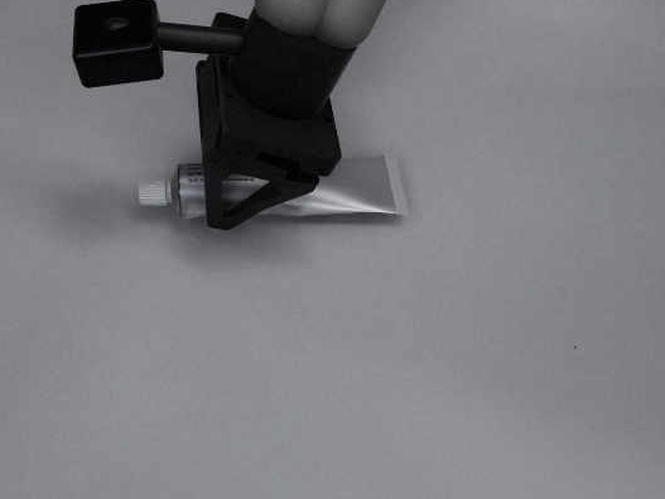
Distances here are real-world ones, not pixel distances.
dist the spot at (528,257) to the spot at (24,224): 12.4 in.
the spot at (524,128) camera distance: 23.7 in.
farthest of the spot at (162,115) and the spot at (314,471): The spot at (162,115).
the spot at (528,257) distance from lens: 20.9 in.
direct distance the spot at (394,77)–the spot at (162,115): 6.6 in.
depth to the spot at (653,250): 21.1 in.
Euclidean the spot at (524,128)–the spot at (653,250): 4.9 in.
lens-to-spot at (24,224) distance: 21.4 in.
